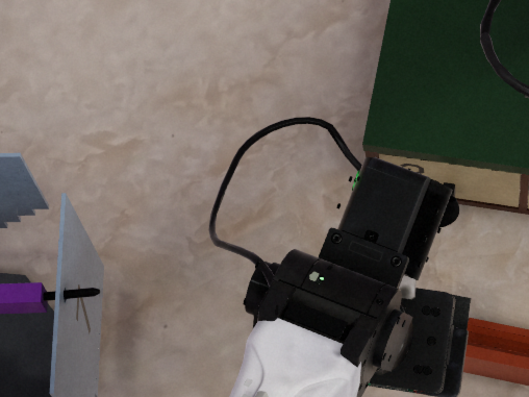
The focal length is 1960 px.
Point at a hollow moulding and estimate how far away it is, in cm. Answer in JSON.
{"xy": [510, 347], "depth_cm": 144.1}
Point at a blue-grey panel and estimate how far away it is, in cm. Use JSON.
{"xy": [87, 271], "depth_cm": 140.5}
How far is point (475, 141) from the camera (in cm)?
142.8
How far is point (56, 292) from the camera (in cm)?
130.9
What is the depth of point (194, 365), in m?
1.477
